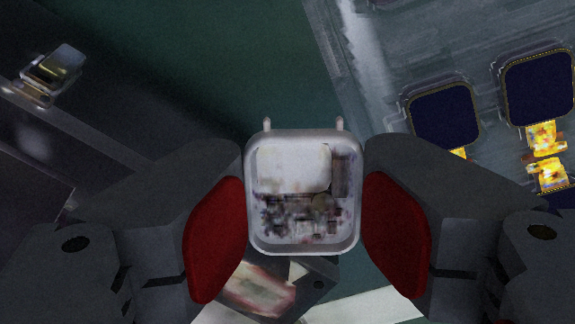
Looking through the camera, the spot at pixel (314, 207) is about 6 in away.
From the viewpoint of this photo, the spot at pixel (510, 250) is 4 in away.
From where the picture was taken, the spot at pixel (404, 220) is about 5 in away.
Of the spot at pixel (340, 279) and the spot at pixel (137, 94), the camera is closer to the spot at pixel (137, 94).
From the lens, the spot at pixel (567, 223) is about 4 in away.
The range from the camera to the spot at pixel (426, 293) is 5 in.
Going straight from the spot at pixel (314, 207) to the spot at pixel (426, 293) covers 2 in.
